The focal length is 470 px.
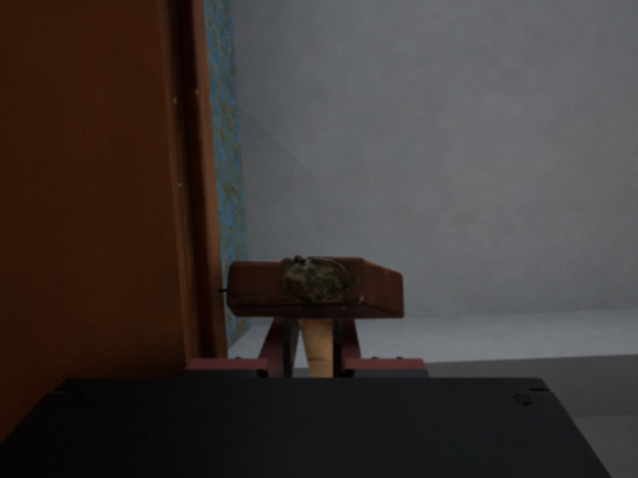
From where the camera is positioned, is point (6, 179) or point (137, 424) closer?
point (137, 424)

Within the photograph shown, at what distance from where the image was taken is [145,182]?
0.16 meters

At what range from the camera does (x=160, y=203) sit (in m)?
0.16

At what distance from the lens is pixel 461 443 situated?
0.11 meters

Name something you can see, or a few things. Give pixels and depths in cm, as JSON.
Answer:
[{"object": "wooden trim strip", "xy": [203, 224], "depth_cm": 17.4}, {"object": "hammer", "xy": [367, 282], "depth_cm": 17.7}]

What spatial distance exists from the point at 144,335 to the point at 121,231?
0.120 ft

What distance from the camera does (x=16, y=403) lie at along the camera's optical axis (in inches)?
6.78

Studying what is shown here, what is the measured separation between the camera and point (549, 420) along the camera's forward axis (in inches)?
4.56

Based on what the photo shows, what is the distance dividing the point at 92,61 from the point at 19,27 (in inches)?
1.06

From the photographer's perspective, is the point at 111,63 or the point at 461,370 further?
the point at 461,370

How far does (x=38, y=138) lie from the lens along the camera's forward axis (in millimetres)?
166

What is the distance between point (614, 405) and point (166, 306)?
201.4cm

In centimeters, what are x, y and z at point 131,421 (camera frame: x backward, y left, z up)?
(-12.0, 4.7, -4.6)

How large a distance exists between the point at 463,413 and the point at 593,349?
2.00 metres

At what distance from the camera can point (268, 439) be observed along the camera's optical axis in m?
0.11

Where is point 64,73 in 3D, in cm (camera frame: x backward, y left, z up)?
(-16.4, 8.5, 5.5)

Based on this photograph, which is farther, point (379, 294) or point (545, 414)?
point (379, 294)

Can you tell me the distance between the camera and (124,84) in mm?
162
